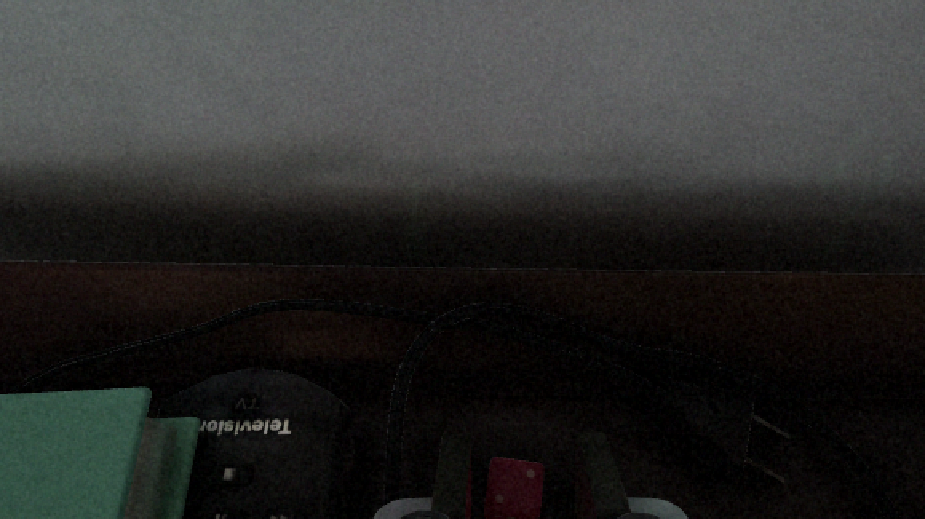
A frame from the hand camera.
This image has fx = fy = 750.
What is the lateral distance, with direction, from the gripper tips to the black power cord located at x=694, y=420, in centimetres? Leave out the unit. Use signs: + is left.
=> -4.5
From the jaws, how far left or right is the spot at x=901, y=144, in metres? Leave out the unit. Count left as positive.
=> -0.112
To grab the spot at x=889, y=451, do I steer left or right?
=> right
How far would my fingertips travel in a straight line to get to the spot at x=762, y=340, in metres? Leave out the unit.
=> 0.075
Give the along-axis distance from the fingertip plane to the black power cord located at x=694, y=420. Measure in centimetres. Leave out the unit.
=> 0.9
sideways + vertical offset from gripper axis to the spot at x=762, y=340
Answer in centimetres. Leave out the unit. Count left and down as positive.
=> (-6.7, -2.5)
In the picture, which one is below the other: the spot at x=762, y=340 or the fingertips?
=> the fingertips
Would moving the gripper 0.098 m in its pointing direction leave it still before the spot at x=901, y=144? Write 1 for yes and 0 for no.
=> 0
